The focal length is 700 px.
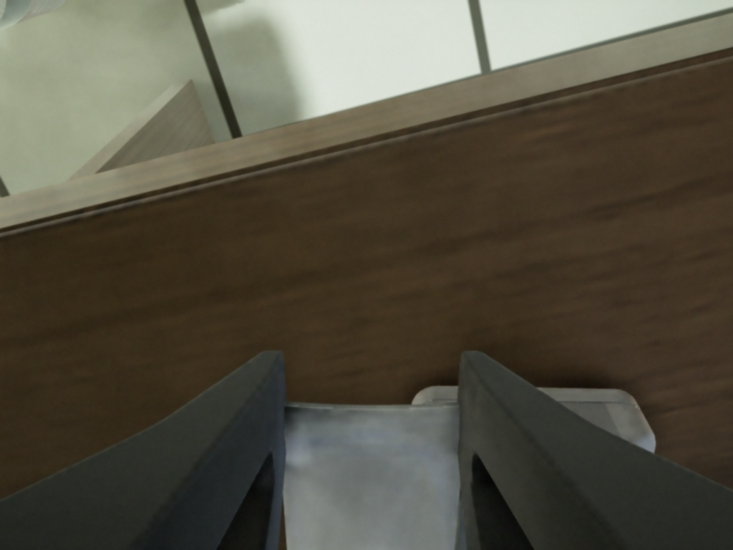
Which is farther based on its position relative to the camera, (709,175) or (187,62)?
(187,62)

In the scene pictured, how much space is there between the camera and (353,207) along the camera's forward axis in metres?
0.122

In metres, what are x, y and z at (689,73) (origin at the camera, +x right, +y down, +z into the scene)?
(0.052, -0.032, 0.112)

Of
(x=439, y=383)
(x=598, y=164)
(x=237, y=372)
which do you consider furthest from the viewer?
(x=439, y=383)

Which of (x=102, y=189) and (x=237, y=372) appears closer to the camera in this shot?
(x=237, y=372)

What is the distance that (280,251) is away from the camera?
0.126 m

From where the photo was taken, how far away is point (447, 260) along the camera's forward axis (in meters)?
0.127

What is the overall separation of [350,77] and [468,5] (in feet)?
0.518

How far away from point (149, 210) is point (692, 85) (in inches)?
3.66

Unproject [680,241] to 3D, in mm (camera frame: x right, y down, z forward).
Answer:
(56, -6, 125)

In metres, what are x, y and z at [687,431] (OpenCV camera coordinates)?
(0.067, 0.033, 0.145)

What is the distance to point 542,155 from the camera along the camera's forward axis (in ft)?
0.387

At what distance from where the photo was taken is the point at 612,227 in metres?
0.124

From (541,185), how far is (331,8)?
741 millimetres

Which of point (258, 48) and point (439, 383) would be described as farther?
point (258, 48)

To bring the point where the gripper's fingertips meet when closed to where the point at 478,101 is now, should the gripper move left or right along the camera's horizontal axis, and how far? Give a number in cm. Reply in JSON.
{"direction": "right", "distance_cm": 1.9}

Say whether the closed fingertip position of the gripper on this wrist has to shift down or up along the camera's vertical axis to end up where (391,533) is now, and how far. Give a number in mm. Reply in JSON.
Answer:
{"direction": "down", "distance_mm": 23}

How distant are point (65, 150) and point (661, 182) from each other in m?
0.875

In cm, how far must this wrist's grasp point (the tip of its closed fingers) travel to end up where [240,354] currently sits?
4.3

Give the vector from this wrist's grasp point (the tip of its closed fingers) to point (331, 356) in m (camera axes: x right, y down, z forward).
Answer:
(-0.008, 0.000, 0.035)

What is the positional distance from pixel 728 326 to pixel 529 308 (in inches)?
1.53

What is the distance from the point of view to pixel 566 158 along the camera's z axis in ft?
0.388

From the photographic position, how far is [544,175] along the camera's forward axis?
4.71 inches

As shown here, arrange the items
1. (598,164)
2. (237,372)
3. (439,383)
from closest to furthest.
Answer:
1. (237,372)
2. (598,164)
3. (439,383)

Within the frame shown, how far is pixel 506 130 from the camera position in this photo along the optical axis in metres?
0.116

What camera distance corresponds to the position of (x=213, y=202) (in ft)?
0.398
